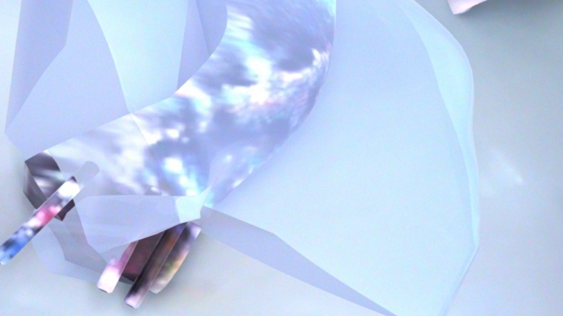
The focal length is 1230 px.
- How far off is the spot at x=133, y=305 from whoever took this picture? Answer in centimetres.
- 43.9 centimeters.
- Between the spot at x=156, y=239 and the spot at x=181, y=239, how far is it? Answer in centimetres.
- 1.0 centimeters.
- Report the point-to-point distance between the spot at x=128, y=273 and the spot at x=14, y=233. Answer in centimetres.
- 4.5 centimeters.
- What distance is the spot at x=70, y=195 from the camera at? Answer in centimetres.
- 43.1 centimeters.
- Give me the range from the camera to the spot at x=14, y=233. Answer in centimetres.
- 42.0 centimeters.
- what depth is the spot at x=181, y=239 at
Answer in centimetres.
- 45.7 centimeters.
